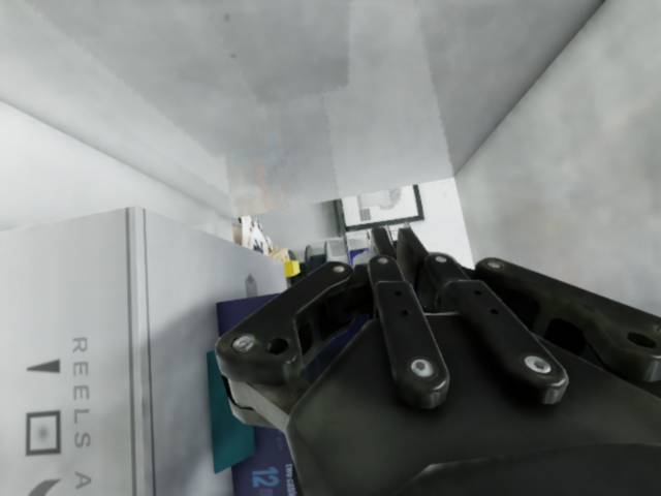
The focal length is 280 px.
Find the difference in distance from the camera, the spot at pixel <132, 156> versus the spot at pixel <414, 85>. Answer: 0.029 m
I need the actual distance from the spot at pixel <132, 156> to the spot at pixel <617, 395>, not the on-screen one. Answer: 0.260 m
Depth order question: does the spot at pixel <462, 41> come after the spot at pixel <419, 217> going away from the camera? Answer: no
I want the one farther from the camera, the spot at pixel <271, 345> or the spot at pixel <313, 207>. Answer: the spot at pixel <313, 207>
